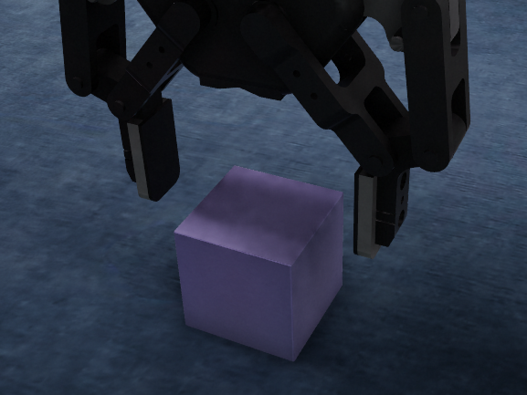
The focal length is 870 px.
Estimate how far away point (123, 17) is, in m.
0.331
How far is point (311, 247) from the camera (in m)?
0.328
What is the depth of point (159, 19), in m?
0.295
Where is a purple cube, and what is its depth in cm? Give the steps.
Pixel: (277, 296)
Edges: (236, 342), (278, 176)
Size in pixels = √((278 - 236)² + (342 - 176)²) = 171 px
Real size ≈ 7.0 cm
Depth = focal length × real size / size in pixels = 870 × 7.0 / 171 = 35.6 cm
